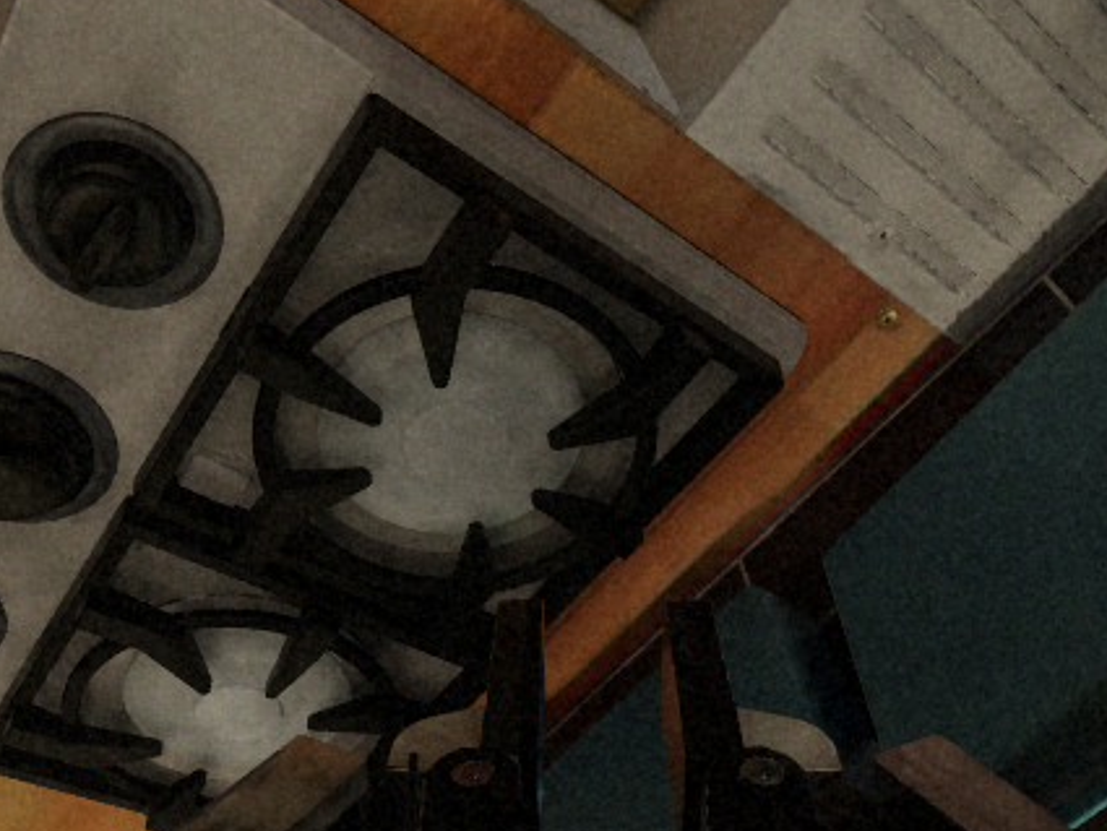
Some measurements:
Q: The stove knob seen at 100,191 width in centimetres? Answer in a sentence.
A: The stove knob seen at 100,191 measures 3.4 centimeters across.
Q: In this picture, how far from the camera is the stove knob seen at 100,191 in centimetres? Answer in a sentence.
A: Looking through the camera, the stove knob seen at 100,191 is about 24.5 centimeters away.
